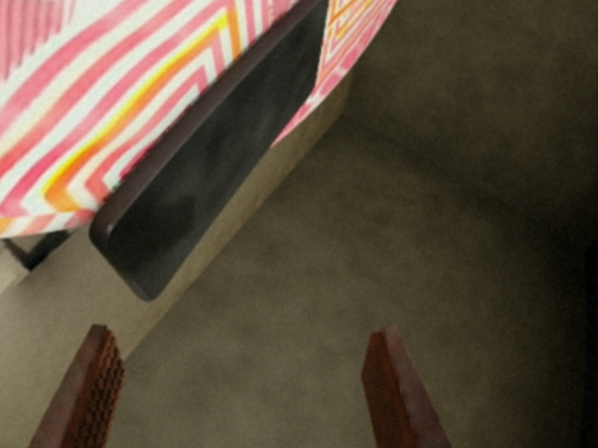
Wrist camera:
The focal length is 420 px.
**Question:** What depth would a depth sensor at the camera report for the black phone at (x=206, y=160)? Roughly is fine.
**Answer:** 0.16 meters.

**Question:** For the log: distance between point (x=199, y=442) and point (x=145, y=150)? Roughly is fine.
**Answer:** 1.91 meters.

**Question:** What depth does the camera see point (x=342, y=73) at? Roughly is fine.
**Answer:** 0.34 meters.

**Question:** How far does the camera sit from point (x=170, y=258)? Roughly is fine.
**Answer:** 0.17 meters.

**Question:** Relative to the camera, is point (x=182, y=419) farther off than point (x=22, y=14)?
**Answer:** Yes.

**Question:** Distance from camera to point (x=199, y=442): does it exceed 3 meters?
**Answer:** No.

**Question:** Is point (x=196, y=222) nearer than 0.39 meters to the camera or not?
**Answer:** Yes.

